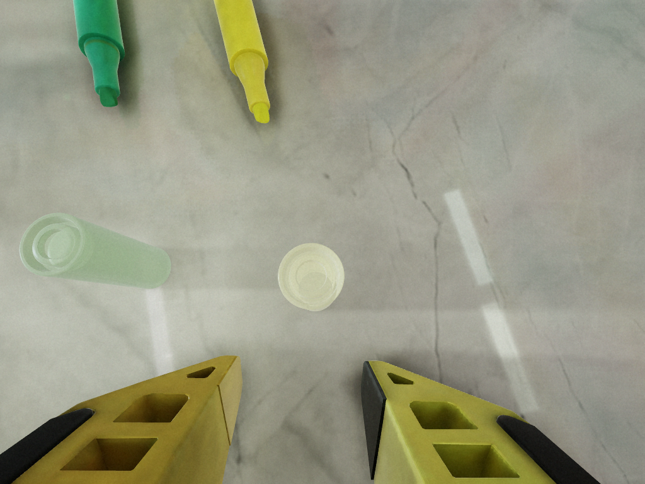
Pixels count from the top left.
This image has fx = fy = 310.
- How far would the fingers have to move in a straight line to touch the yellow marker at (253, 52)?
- 11.3 centimetres
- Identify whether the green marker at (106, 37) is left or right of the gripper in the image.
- left
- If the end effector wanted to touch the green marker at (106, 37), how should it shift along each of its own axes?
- left 7.6 centimetres, then up 9.4 centimetres, then forward 7.3 centimetres
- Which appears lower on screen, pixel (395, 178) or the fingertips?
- the fingertips
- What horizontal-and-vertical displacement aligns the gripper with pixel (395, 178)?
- right 3.4 centimetres, then up 4.5 centimetres
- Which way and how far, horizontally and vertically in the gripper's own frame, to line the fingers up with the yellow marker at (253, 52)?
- left 2.0 centimetres, then up 8.9 centimetres
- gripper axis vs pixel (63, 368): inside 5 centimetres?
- nope
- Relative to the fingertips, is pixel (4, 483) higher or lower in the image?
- lower
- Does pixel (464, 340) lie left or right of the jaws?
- right
